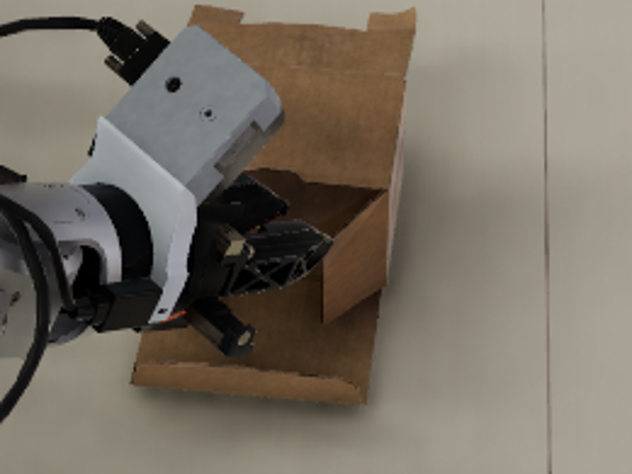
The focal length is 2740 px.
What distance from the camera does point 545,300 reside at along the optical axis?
119.4 centimetres

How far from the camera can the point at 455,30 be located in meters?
1.300

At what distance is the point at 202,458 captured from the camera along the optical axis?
114.7 cm

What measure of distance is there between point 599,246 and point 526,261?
0.110ft

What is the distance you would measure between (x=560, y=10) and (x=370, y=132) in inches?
7.07

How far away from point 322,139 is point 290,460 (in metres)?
0.137

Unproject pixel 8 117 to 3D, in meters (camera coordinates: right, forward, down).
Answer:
(-0.142, 1.273, -0.055)

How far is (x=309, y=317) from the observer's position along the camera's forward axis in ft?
3.902

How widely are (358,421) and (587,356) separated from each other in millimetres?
104

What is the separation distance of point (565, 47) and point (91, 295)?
0.380 meters

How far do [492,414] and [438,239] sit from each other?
0.099 m

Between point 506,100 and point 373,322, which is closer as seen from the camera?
point 373,322

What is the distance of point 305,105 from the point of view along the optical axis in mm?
1178

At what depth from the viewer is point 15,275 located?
0.950 metres

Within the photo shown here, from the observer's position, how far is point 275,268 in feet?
3.520

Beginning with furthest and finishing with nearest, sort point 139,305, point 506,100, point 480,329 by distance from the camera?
point 506,100 > point 480,329 > point 139,305

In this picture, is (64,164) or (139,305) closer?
(139,305)

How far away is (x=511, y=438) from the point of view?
1.147 meters

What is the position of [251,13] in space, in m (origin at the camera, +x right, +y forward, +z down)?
(-0.031, 1.312, -0.107)

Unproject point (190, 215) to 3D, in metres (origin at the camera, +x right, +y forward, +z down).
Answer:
(-0.046, 1.011, -0.008)

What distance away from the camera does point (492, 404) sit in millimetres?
1159

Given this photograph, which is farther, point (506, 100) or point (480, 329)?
point (506, 100)

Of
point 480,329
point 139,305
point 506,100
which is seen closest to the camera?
point 139,305
